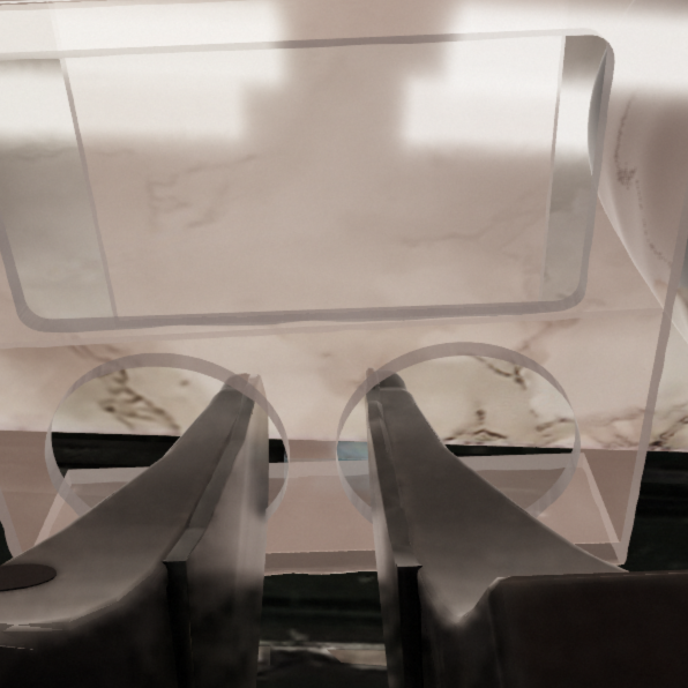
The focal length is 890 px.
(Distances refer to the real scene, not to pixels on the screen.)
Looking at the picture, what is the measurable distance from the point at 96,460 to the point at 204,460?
0.158 meters

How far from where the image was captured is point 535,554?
0.076m

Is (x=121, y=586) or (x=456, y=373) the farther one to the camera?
(x=456, y=373)

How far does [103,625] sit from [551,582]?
36mm

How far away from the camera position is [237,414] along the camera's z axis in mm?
125

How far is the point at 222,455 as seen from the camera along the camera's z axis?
109 millimetres

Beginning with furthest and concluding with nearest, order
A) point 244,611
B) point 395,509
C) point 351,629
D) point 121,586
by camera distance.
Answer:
point 351,629 > point 244,611 > point 395,509 > point 121,586

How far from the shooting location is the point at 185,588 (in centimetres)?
7.8

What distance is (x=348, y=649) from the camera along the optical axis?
28.8cm

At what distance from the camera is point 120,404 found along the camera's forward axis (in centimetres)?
24.1

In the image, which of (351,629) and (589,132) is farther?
(351,629)

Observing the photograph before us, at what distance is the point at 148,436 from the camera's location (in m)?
0.261

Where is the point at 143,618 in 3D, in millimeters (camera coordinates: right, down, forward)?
(-16, 22, 69)

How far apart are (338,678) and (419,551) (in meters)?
0.235

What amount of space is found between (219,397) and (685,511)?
18.1 cm

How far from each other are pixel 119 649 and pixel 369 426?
0.058 m

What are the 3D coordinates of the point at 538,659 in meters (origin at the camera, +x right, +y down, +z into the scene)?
(0.007, 0.012, 0.032)

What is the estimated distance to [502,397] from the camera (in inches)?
9.57

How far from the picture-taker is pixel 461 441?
250 millimetres

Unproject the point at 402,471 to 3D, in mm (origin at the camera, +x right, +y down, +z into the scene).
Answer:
(7, 14, 101)

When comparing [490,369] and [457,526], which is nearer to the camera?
[457,526]

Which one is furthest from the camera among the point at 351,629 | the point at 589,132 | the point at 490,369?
the point at 351,629
